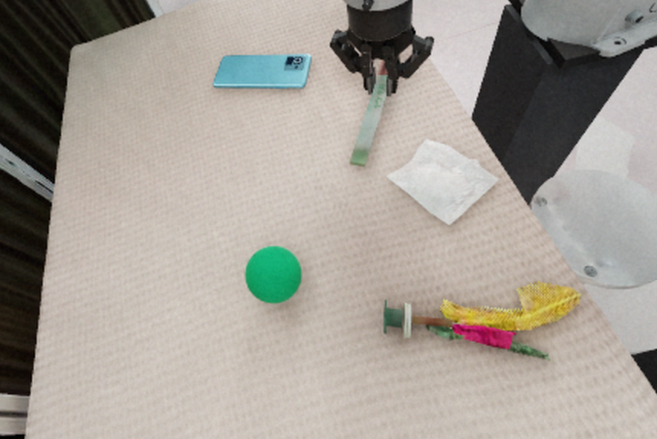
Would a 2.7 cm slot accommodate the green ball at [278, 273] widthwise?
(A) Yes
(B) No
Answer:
(B) No
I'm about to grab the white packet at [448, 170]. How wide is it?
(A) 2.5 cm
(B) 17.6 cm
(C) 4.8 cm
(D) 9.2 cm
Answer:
(D) 9.2 cm
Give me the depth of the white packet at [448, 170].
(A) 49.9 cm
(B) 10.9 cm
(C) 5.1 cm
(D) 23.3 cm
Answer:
(A) 49.9 cm
